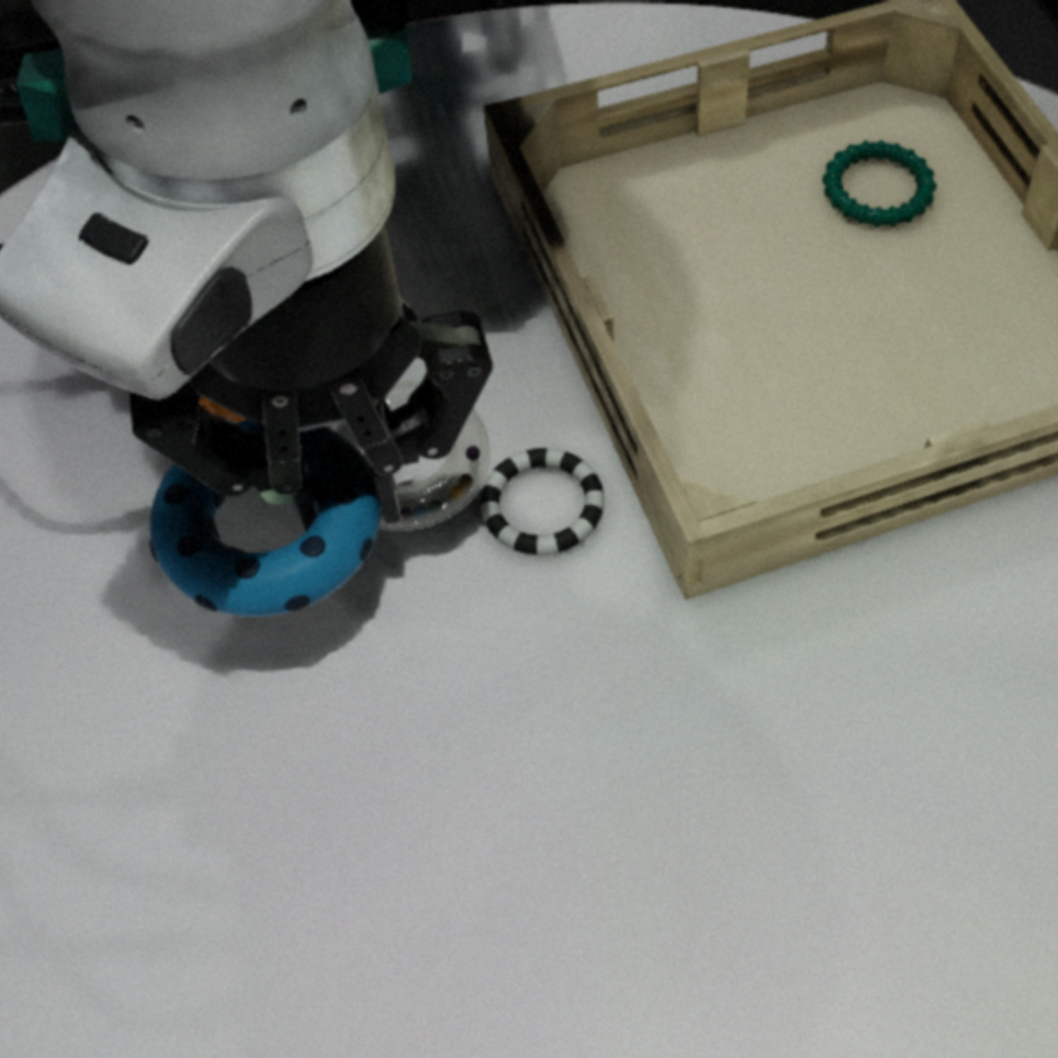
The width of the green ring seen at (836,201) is 2.4 inches.
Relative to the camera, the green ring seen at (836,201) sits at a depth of 31.0 inches.
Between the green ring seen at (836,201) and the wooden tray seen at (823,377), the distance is 4.7 inches.
